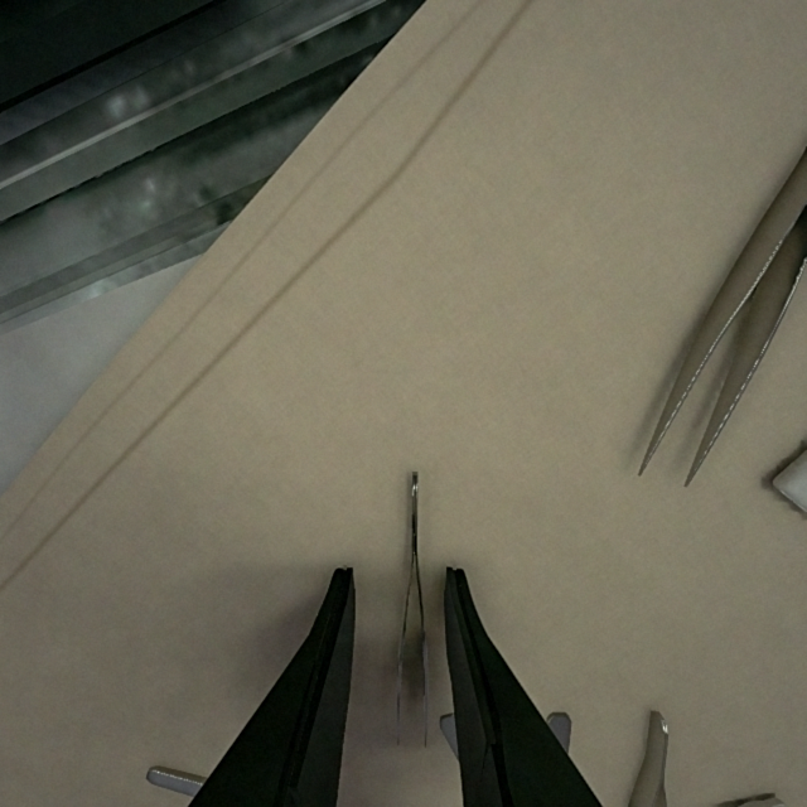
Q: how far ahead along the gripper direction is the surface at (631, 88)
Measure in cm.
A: 0.5 centimetres
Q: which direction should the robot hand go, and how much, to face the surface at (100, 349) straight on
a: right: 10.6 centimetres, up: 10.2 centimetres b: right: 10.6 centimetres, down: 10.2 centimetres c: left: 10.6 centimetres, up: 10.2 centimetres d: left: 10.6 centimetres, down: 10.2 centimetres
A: c: left: 10.6 centimetres, up: 10.2 centimetres
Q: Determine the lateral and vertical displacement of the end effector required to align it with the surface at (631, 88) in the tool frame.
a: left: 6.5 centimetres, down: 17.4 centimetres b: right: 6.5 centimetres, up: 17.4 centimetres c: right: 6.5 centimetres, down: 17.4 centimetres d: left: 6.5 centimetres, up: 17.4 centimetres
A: b: right: 6.5 centimetres, up: 17.4 centimetres
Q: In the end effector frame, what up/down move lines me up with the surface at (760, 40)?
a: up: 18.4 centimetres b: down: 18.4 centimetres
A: a: up: 18.4 centimetres
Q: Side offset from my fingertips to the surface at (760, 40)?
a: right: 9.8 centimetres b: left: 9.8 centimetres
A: a: right: 9.8 centimetres
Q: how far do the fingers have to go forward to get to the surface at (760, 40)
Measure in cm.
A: 0.5 centimetres
